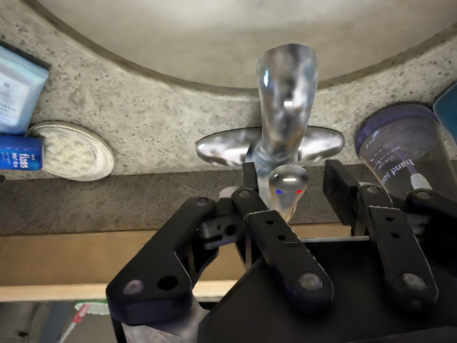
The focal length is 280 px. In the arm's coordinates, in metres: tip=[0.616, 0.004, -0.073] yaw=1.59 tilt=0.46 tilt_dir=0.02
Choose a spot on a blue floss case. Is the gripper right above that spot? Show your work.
Blue floss case: at (21, 147)
Spot straight below the gripper: (287, 169)
Gap right in the image ≈ -0.238 m
Gap up in the image ≈ -0.046 m (measured parallel to the ground, though from here the point appears above the landing spot)
Image right, in the arm's axes = (cos(yaw), sin(yaw)) = (cos(1.59), sin(1.59)) = (-0.019, 1.000)
Image up, in the arm's axes = (-sin(yaw), cos(yaw)) = (-1.000, -0.019)
Move = gap right · image right + gap up · image up = -0.238 · (-0.019, 1.000) + (-0.046) · (-1.000, -0.019) = (0.051, -0.237) m
Goal = tip + move = (0.616, 0.004) + (0.051, -0.237) = (0.667, -0.233) m
Distance to move = √(0.051² + (-0.237)²) = 0.242 m
Lined up (within 0.02 m)? 0.242 ≥ 0.02, so no
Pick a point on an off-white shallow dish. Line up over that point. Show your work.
Off-white shallow dish: at (73, 146)
Spot straight below the gripper: (287, 169)
Gap right in the image ≈ -0.207 m
Gap up in the image ≈ -0.072 m (measured parallel to the ground, though from here the point appears above the landing spot)
Image right, in the arm's axes = (cos(yaw), sin(yaw)) = (cos(1.59), sin(1.59)) = (-0.019, 1.000)
Image up, in the arm's axes = (-sin(yaw), cos(yaw)) = (-1.000, -0.019)
Move = gap right · image right + gap up · image up = -0.207 · (-0.019, 1.000) + (-0.072) · (-1.000, -0.019) = (0.076, -0.206) m
Goal = tip + move = (0.616, 0.004) + (0.076, -0.206) = (0.692, -0.202) m
Distance to move = √(0.076² + (-0.206)²) = 0.220 m
Lined up to begin with (within 0.02 m)? 0.220 ≥ 0.02, so no
